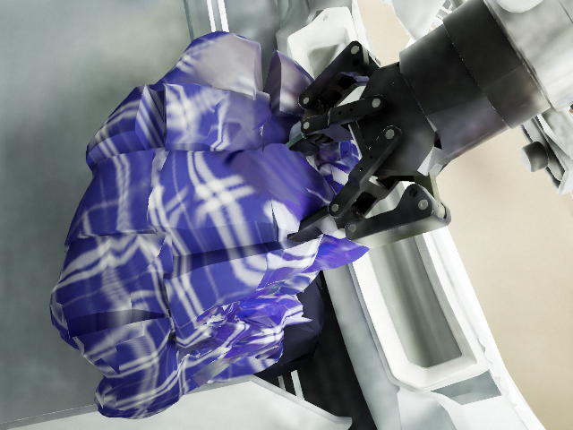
**Depth ordering question: the blue cloth near column 150, row 230 in front of pixel column 38, row 225 relative to the camera? True or false?**
True.

**Depth reading at pixel column 225, row 194?**
349 mm.

**For the log: distance between pixel column 225, row 194 and the blue cloth near column 150, row 230?**
53 mm.

**i need the depth for pixel column 92, row 282**
312 mm.

**Please tell me the depth of pixel column 244, row 226 as seen from the camera.**
344 mm.

**From where this photo was taken, how far away is pixel column 530, row 357?**
1875 mm.

**depth from camera for pixel column 158, row 281**
324 mm.

**Tell me the distance from the camera to pixel column 525, row 159.**
349 mm.

